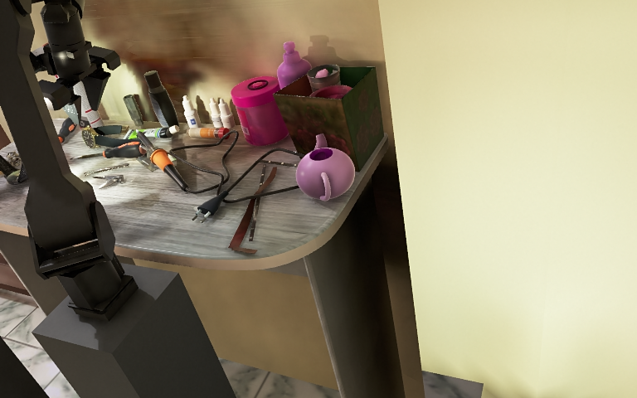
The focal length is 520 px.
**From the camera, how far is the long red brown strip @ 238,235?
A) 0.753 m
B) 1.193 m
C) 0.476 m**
A

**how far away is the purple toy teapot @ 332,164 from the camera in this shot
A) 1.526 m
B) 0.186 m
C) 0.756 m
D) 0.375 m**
C

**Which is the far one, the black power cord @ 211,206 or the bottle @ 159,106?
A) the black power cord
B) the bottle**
B

